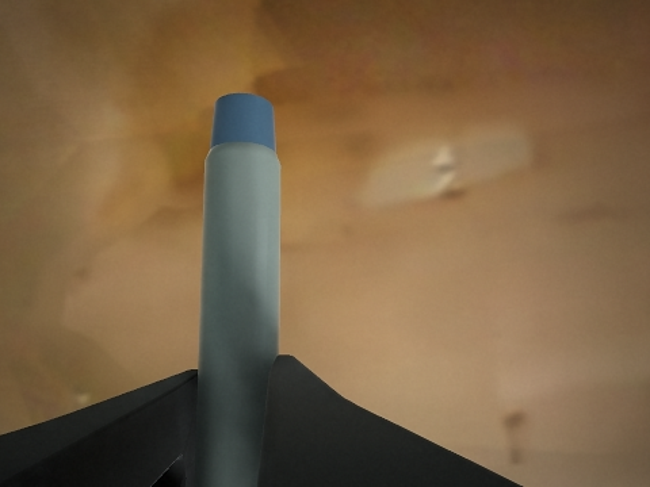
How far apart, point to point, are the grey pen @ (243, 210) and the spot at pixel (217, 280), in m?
0.012 m

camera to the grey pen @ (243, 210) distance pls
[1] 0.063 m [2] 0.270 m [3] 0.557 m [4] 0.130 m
1

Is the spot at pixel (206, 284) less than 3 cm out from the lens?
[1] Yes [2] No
2

